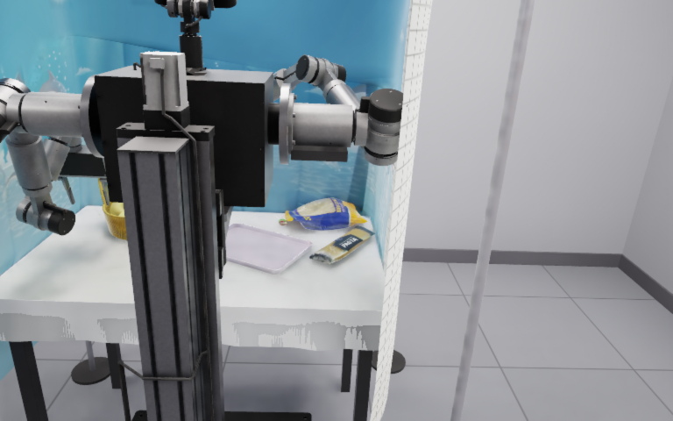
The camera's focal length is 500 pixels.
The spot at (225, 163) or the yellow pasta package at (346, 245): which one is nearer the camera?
The spot at (225, 163)
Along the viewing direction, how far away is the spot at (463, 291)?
~279 cm
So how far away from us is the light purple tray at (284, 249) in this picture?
~150 cm
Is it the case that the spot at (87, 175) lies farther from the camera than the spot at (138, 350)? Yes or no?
No
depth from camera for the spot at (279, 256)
~146 cm
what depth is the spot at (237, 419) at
~141 cm
